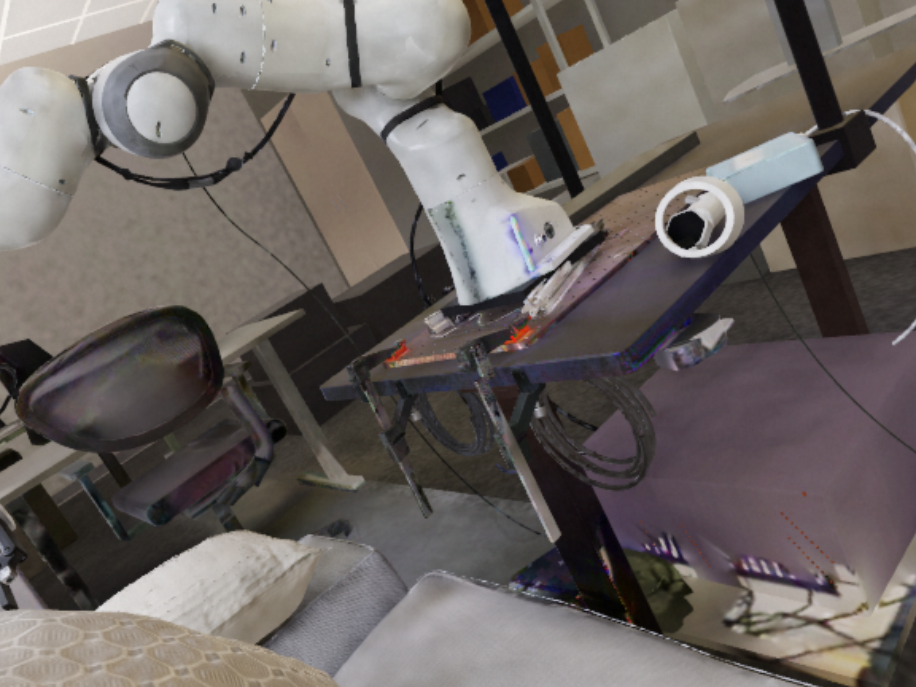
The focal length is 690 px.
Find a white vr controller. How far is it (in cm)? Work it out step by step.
Position in the image: (687, 229)
Edge pixels: (699, 176), (699, 257)
Span in pixels = 257 − 176 = 81 px
Physical span ≈ 8.8 cm
Depth = focal length × physical span ÷ span in pixels = 690 × 8.8 ÷ 81 = 75.0 cm
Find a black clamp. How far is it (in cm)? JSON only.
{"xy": [396, 450], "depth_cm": 99.4}
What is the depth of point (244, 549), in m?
1.009
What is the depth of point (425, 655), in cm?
90.2
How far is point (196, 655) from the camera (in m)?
0.577
